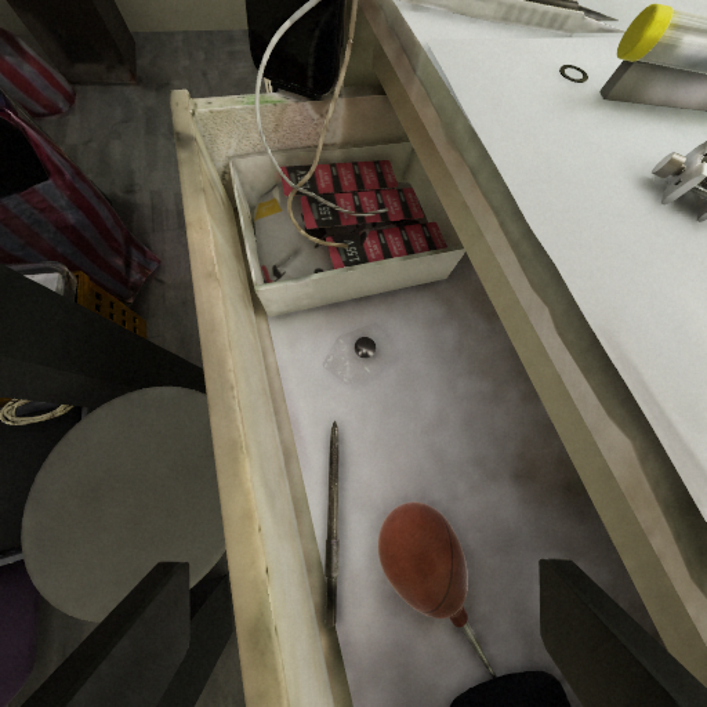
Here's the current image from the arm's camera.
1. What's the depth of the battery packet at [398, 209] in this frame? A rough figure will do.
27cm
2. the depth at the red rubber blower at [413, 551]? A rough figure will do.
16cm
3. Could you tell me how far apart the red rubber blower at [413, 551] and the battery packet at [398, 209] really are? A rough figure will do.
31cm
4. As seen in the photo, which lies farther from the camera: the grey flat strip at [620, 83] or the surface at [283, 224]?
the surface at [283, 224]
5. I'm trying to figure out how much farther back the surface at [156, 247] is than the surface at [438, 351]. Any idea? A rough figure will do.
75cm
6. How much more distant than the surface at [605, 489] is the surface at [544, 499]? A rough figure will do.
10cm
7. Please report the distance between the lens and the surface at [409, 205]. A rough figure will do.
27cm
